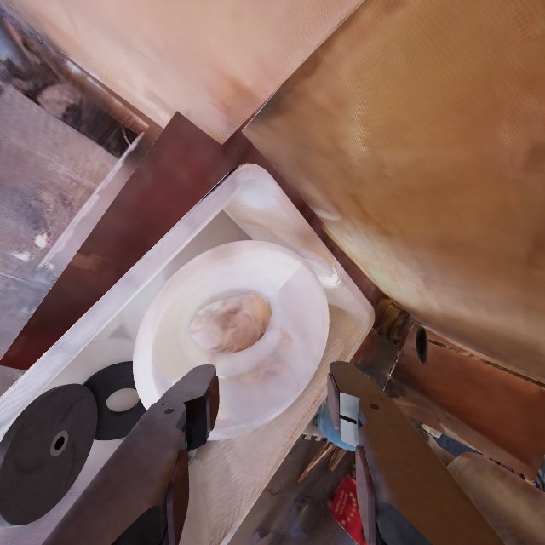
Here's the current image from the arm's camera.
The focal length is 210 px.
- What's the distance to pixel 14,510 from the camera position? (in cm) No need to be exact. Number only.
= 23
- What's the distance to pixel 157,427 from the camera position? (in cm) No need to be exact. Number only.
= 11
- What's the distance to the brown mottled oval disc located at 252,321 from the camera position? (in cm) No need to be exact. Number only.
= 47
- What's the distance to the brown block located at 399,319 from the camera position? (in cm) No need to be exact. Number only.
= 96
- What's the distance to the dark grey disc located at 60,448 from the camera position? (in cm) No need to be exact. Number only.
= 29
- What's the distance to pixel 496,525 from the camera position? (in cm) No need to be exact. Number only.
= 44
